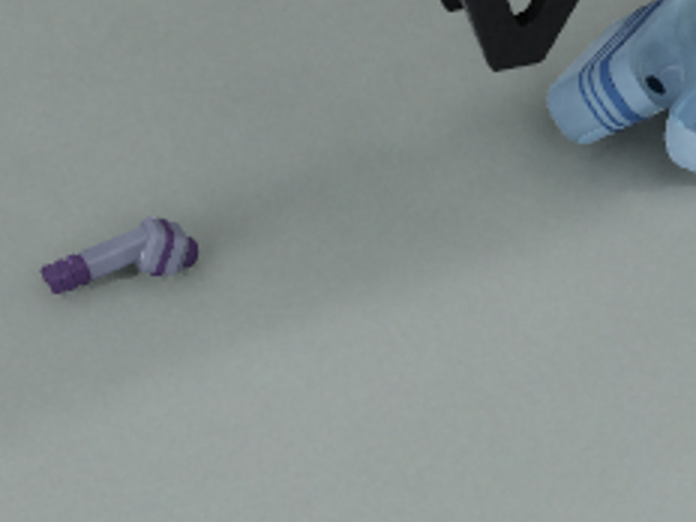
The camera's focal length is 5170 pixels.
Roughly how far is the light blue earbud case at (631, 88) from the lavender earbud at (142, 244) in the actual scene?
~0.14 m
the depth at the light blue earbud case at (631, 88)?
~1.36 m
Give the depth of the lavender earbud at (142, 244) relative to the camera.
~1.33 m
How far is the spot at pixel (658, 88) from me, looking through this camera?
~1.37 m
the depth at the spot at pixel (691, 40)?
~1.39 m
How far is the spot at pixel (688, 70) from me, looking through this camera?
~1.38 m
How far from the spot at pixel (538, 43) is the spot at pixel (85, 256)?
~0.13 m
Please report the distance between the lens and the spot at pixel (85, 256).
~1.33 m
